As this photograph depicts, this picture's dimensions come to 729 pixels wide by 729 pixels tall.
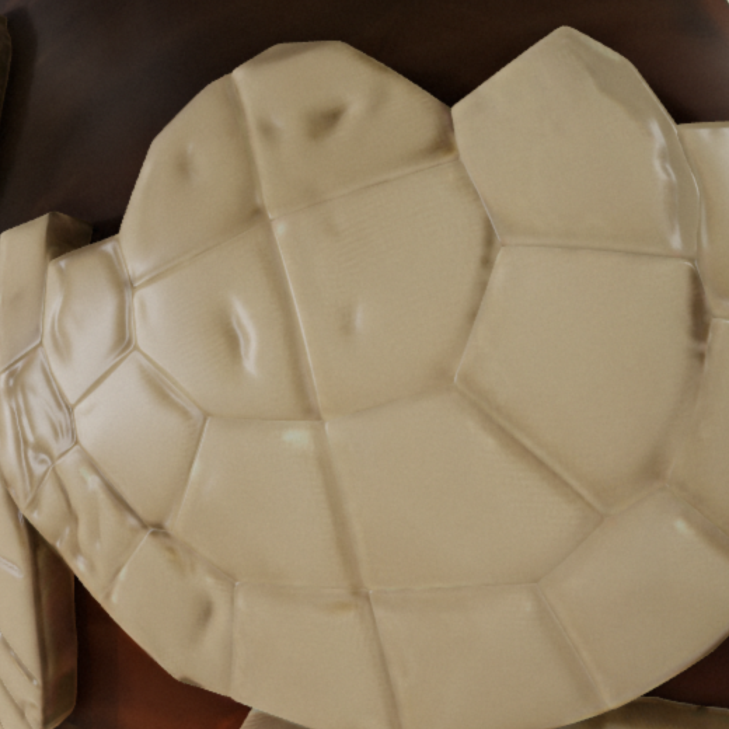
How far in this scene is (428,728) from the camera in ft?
0.308

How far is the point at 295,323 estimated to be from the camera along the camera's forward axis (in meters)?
0.109

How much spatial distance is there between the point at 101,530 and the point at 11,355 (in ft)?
0.244

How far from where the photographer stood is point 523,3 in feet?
0.376

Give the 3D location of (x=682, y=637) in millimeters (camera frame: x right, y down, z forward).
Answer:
(71, 57, 77)

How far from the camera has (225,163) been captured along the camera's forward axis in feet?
0.374

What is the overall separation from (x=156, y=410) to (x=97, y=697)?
0.523 ft

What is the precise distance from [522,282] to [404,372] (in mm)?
31

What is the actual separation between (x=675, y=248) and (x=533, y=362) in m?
0.039

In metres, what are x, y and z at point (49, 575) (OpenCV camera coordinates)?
(-0.121, 0.078, 0.144)

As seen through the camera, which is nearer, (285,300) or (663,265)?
(663,265)

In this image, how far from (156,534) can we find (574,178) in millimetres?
135

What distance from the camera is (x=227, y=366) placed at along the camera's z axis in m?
0.113

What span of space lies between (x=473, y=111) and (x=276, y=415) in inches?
3.26

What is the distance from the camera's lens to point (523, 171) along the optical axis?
0.092m

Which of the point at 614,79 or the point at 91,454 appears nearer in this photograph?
the point at 614,79

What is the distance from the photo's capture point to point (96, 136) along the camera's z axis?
6.36 inches

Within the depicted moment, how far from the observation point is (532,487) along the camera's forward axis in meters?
0.091

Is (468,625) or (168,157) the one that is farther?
(168,157)

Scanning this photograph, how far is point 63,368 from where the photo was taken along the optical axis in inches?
5.18

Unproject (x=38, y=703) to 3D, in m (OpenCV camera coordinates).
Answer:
(-0.144, 0.144, 0.138)
